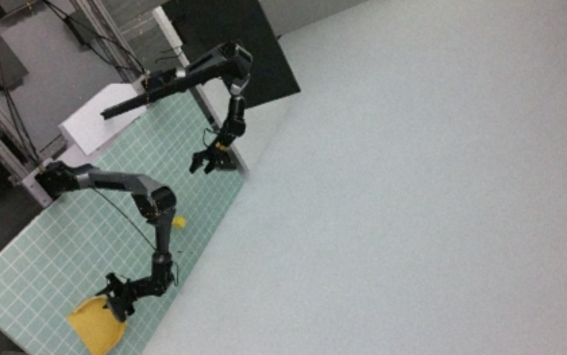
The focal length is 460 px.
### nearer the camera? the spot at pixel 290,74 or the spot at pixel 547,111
the spot at pixel 547,111

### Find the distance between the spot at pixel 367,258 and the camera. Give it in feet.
4.8ft

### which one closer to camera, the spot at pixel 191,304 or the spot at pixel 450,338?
the spot at pixel 450,338

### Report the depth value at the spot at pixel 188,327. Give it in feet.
5.1ft

